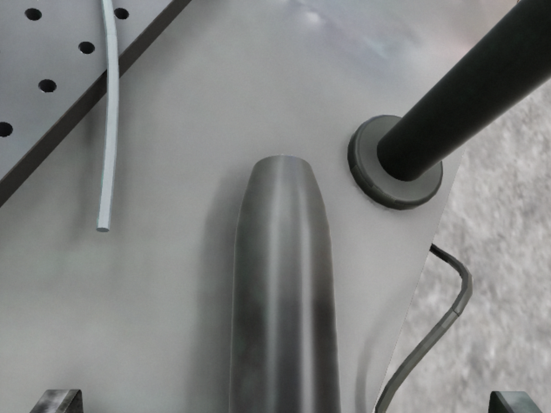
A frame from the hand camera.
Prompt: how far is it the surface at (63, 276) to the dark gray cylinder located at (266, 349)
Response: Somewhere around 8.2 centimetres.

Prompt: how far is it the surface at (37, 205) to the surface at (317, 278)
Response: Somewhere around 11.2 centimetres.

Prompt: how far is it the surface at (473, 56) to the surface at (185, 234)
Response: Somewhere around 13.1 centimetres.

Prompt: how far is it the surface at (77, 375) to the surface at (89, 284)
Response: Somewhere around 3.3 centimetres.

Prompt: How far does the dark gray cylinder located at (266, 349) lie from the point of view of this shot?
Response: Maybe 16.4 centimetres.

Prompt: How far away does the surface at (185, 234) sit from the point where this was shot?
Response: The surface at (185, 234) sits about 20.8 centimetres away.

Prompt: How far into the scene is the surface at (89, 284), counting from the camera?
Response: Estimated at 18.8 centimetres.

